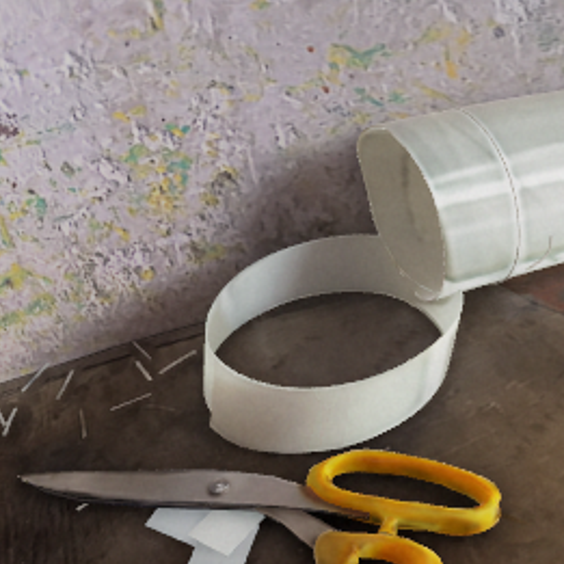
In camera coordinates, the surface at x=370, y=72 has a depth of 44.2 cm.
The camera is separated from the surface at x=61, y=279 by 45.9 cm.
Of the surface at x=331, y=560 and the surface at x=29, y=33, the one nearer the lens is the surface at x=331, y=560.
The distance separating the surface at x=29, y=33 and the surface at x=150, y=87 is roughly 8.0 cm.
